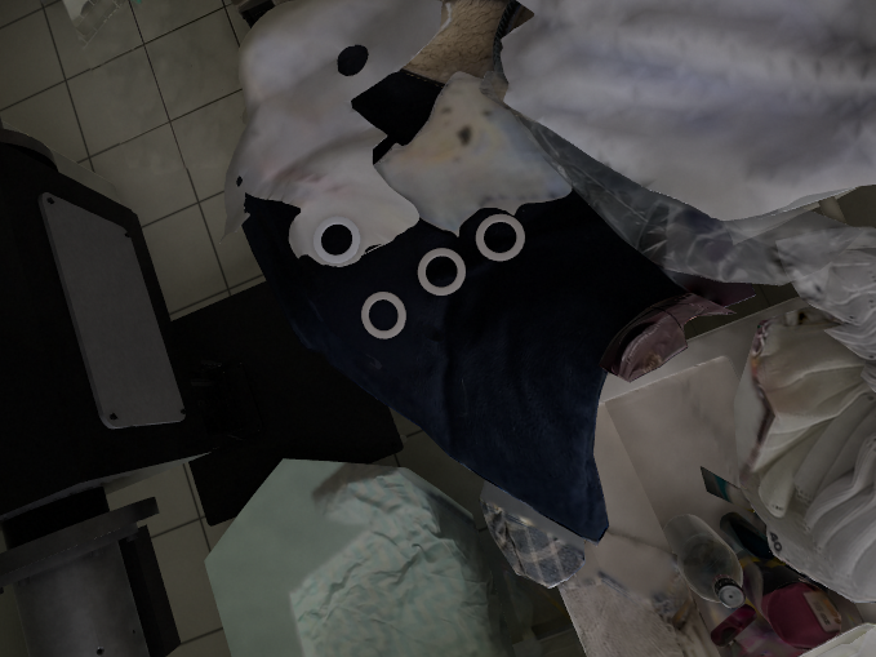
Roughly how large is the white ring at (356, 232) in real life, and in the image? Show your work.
Actual size ≈ 5.6 cm
Opposite edges: (316, 250), (358, 229)
Apparent size = √((358 - 316)² + (250 - 229)²) = 47 px
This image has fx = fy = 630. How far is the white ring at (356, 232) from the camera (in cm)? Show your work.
Depth = focal length × actual size / apparent size = 630 × 5.6 / 47 = 75.1 cm
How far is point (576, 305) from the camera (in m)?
0.708
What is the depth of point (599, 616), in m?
0.845
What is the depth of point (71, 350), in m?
0.497
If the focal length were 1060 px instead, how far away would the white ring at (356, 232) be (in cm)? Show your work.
Depth = focal length × actual size / apparent size = 1060 × 5.6 / 47 = 126.3 cm
